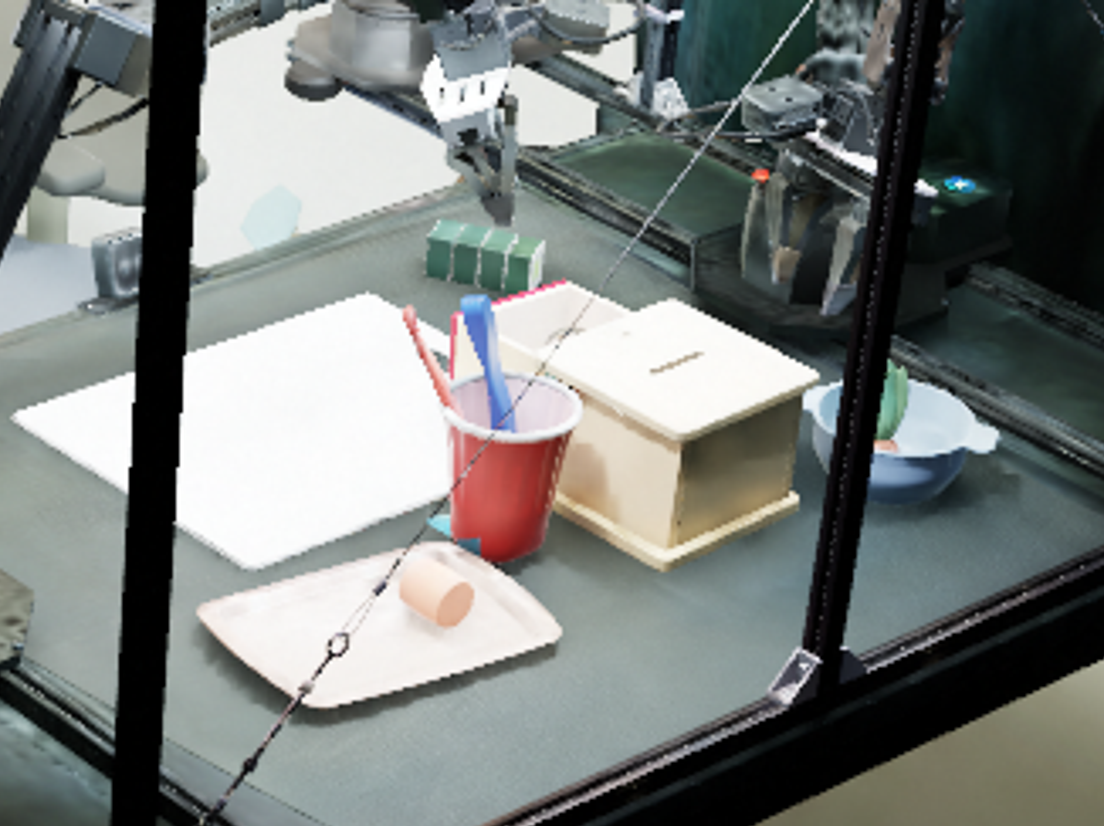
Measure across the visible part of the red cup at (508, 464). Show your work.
Physical span ~ 8.3 cm
Opposite edges: (447, 471), (565, 459)
Span in pixels = sqrt((565 - 447)**2 + (471 - 459)**2) = 119 px
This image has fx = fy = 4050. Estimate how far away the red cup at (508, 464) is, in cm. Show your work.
Depth = focal length * physical span / span in pixels = 4050 * 8.3 / 119 = 282.5 cm
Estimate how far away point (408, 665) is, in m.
2.753
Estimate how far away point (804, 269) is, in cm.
319.0
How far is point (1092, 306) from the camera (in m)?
3.252
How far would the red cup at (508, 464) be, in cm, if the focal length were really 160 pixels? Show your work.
Depth = focal length * physical span / span in pixels = 160 * 8.3 / 119 = 11.2 cm
